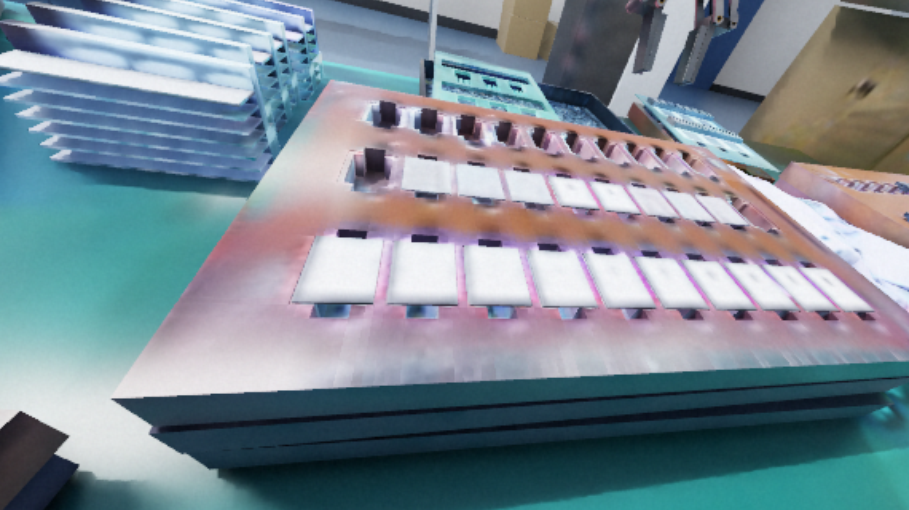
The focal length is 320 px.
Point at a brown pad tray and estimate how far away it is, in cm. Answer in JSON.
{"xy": [276, 357], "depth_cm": 7.3}
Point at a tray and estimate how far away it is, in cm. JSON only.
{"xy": [515, 415], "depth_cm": 9.9}
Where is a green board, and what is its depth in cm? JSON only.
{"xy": [477, 78], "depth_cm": 32.2}
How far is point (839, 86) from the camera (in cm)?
58.0
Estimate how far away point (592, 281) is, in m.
0.116
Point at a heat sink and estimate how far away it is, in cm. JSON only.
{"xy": [134, 98], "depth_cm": 15.5}
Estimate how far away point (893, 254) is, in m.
0.226
